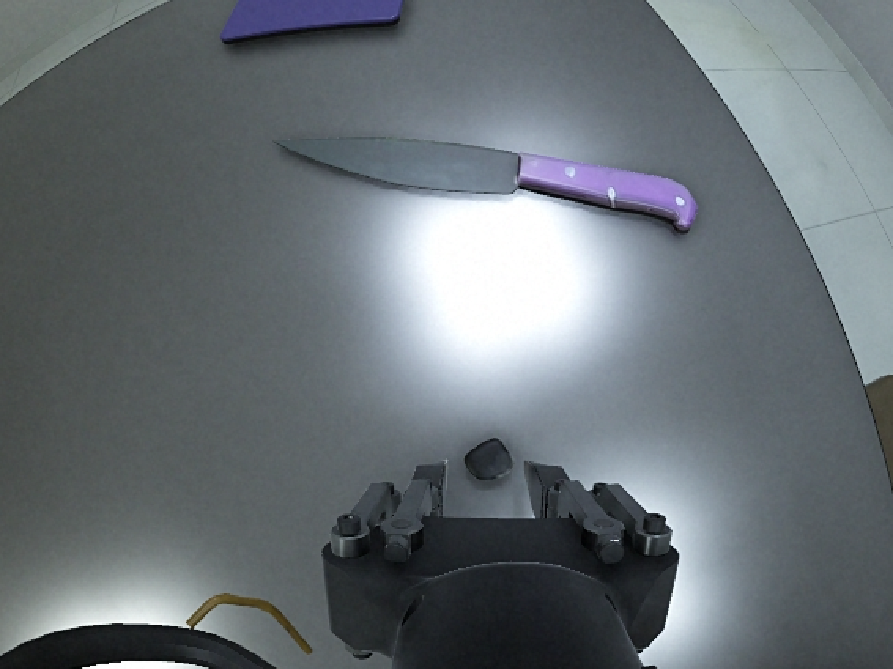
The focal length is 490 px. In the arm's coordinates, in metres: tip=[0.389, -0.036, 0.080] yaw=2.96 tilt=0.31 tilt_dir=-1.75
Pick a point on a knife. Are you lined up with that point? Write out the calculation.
Knife: at (569, 184)
Where the gripper would land: (485, 465)
Gap right in the picture: about 0.049 m
Gap up in the picture: about 0.161 m
Picture right, in the arm's axes = (cos(yaw), sin(yaw)) = (cos(2.96), sin(2.96)) = (-0.984, 0.181)
Picture up, in the arm's axes = (-sin(yaw), cos(yaw)) = (-0.181, -0.984)
Move = gap right * picture right + gap up * picture up = 0.049 * (-0.984, 0.181) + 0.161 * (-0.181, -0.984) = (-0.077, -0.150) m
Goal = tip + move = (0.389, -0.036) + (-0.077, -0.150) = (0.312, -0.186) m
Distance to move = sqrt((-0.077)^2 + (-0.150)^2) = 0.169 m
Lined up (within 0.02 m)? 0.169 >= 0.02, so no
